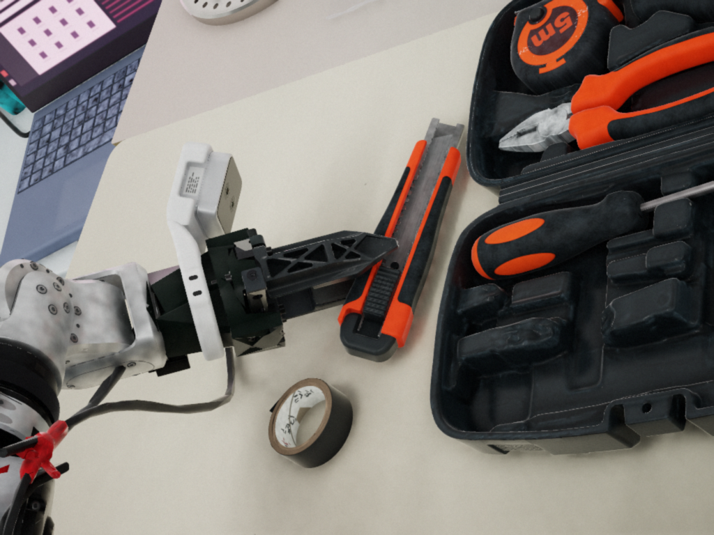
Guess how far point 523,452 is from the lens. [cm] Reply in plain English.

66.7 cm from the camera.

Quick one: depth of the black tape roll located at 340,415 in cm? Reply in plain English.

Estimated at 74.9 cm.

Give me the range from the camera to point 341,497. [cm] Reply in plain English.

Point 341,497 sits about 73.3 cm away.

